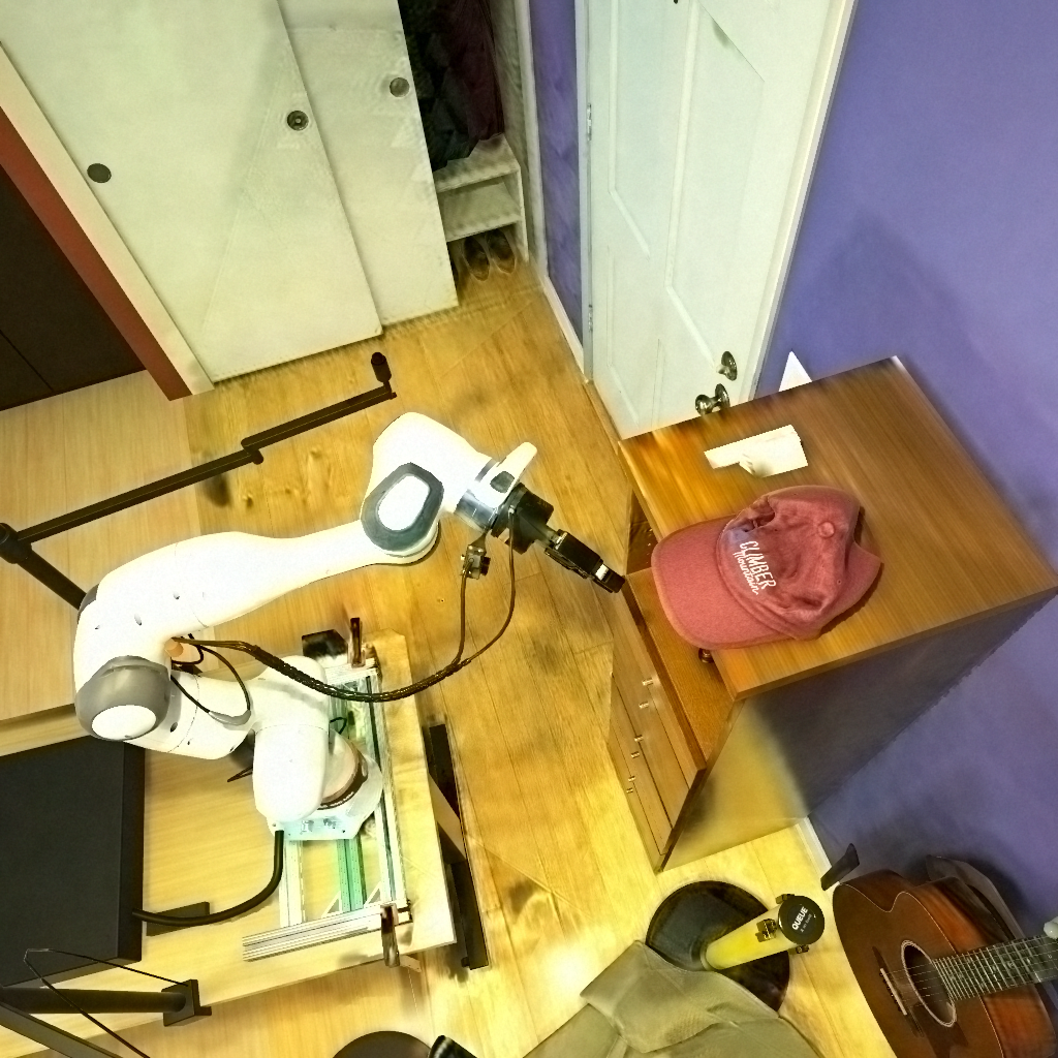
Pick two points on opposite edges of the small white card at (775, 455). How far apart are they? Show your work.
Actual span ~ 7.6 cm
Opposite edges: (741, 467), (801, 447)
Span in pixels = sqrt((801 - 741)**2 + (467 - 447)**2) = 63 px
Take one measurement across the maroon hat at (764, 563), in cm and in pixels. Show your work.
Actual span ~ 15.7 cm
Opposite edges: (743, 509), (794, 638)
Span in pixels = sqrt((794 - 743)**2 + (638 - 509)**2) = 139 px
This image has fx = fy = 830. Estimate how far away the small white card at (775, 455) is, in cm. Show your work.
Depth = focal length * actual span / span in pixels = 830 * 7.6 / 63 = 100.1 cm
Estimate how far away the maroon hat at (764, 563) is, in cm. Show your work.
Depth = focal length * actual span / span in pixels = 830 * 15.7 / 139 = 93.7 cm
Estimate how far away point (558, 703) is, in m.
2.455
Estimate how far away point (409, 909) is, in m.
1.499
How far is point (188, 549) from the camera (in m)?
0.976
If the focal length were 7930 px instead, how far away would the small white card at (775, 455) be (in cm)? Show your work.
Depth = focal length * actual span / span in pixels = 7930 * 7.6 / 63 = 956.6 cm
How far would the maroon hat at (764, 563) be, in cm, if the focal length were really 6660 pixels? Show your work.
Depth = focal length * actual span / span in pixels = 6660 * 15.7 / 139 = 752.2 cm
